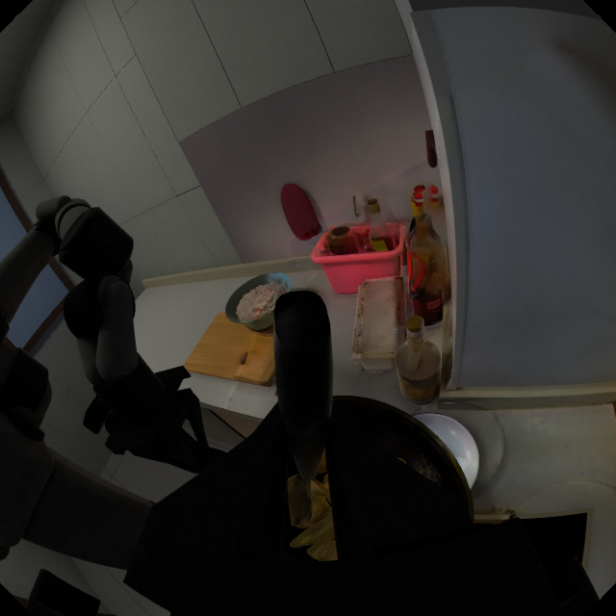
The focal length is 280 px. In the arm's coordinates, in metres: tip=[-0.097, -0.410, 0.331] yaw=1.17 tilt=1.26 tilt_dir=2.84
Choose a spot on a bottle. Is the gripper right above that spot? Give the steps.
Bottle: pixel (416, 383)
Going straight down, the gripper lands at: (390, 512)
Gap right in the image ~ 0.089 m
Gap up in the image ~ 0.211 m
Image right, in the arm's axes = (cos(yaw), sin(yaw)) = (cos(1.17), sin(1.17)) = (0.390, 0.921)
Image up, in the arm's axes = (-sin(yaw), cos(yaw)) = (-0.921, 0.390)
Move = gap right * image right + gap up * image up = 0.089 * (0.390, 0.921) + 0.211 * (-0.921, 0.390) = (-0.160, 0.164) m
New position = tip + move = (-0.097, -0.410) + (-0.160, 0.164) = (-0.257, -0.246) m
Distance to move = sqrt((-0.160)**2 + 0.164**2) = 0.229 m
Lined up (within 0.02 m)? 0.229 >= 0.02, so no
